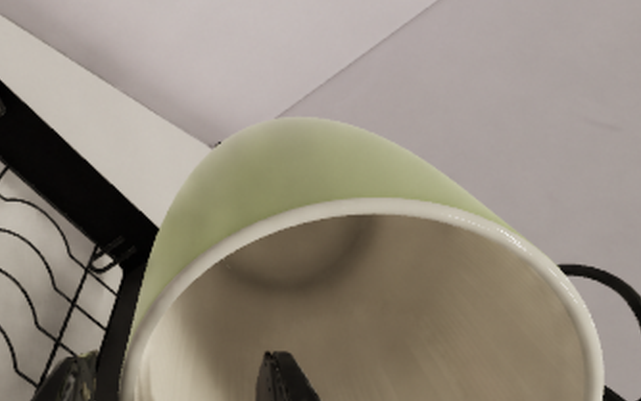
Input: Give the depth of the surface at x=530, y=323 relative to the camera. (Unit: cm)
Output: 12.3 centimeters
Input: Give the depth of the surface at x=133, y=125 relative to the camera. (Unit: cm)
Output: 62.1 centimeters
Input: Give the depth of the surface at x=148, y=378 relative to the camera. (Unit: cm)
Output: 11.3 centimeters
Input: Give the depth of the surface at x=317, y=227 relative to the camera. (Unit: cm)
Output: 19.4 centimeters
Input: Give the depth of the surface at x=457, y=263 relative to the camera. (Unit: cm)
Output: 15.4 centimeters
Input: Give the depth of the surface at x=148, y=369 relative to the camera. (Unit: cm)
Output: 11.5 centimeters
